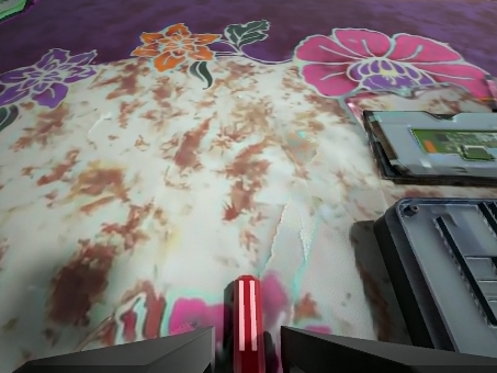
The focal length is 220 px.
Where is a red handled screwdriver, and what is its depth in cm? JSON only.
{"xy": [248, 338], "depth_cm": 9.0}
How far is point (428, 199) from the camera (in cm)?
11.1
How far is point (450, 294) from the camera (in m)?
0.09
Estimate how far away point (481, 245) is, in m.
0.10
